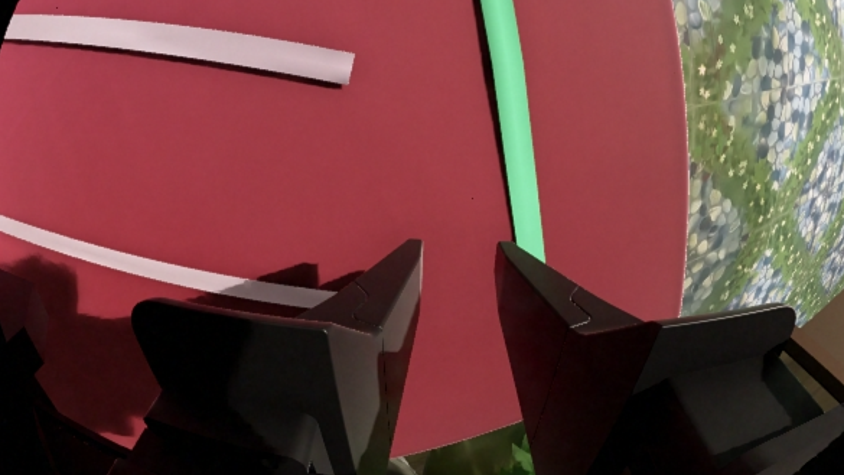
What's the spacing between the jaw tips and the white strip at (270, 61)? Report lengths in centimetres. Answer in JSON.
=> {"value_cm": 8.1}
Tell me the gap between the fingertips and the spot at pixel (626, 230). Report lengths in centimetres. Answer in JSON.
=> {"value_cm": 8.3}
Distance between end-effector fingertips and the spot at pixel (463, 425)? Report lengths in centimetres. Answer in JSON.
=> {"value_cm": 12.4}
